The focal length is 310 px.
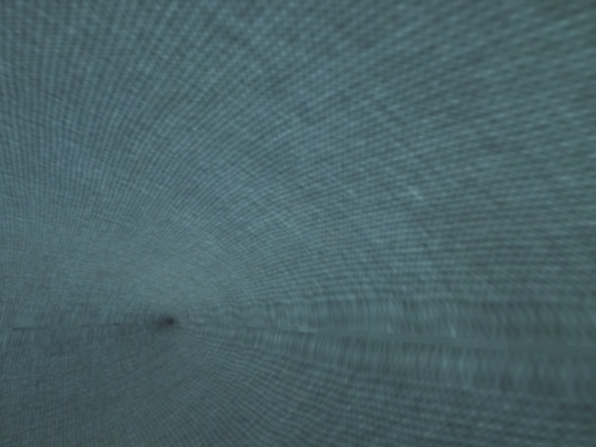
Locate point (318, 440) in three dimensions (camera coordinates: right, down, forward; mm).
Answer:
(6, 64, 91)

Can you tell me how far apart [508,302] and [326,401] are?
0.066 meters

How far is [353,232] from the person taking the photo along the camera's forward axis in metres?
0.104

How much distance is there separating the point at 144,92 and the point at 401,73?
71 millimetres

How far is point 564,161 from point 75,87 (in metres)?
0.128

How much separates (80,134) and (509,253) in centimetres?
14.3

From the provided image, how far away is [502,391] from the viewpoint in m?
0.075

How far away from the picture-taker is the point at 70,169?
13.2 cm

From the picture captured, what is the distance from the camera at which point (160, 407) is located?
7.54 inches

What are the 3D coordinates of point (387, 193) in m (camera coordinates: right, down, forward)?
(0.025, -0.009, 0.088)

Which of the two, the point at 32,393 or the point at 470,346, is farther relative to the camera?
the point at 32,393

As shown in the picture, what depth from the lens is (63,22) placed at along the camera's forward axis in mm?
77

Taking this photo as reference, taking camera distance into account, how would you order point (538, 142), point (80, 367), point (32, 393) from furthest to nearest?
point (80, 367)
point (32, 393)
point (538, 142)

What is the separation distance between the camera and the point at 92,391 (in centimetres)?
23.4

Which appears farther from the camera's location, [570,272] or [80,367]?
[80,367]

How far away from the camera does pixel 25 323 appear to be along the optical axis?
0.833 ft

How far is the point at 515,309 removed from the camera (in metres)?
0.081

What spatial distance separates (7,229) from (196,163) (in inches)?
5.99

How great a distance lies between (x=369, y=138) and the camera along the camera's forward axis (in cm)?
7.8

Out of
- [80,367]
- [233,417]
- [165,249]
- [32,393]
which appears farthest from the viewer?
[80,367]

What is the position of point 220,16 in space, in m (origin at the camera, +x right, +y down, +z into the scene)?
(-0.017, -0.045, 0.067)

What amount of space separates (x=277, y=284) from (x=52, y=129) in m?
0.115

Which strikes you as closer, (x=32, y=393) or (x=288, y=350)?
(x=288, y=350)
